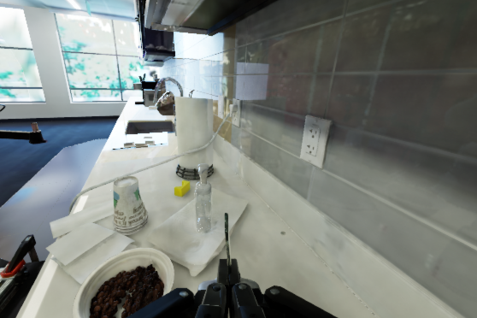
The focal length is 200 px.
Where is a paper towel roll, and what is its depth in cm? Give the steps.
Location: (189, 128)
Edge pixels: (193, 97), (196, 148)
Apparent span = √((196 − 193)² + (148 − 97)²) = 51 px
Physical span ≈ 19.7 cm
Distance from the camera = focal length × physical span / apparent span = 200 × 19.7 / 51 = 77.3 cm
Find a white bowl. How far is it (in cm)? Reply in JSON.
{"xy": [83, 309], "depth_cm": 31.5}
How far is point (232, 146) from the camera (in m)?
0.922
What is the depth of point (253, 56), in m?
0.699
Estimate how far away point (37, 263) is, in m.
0.546
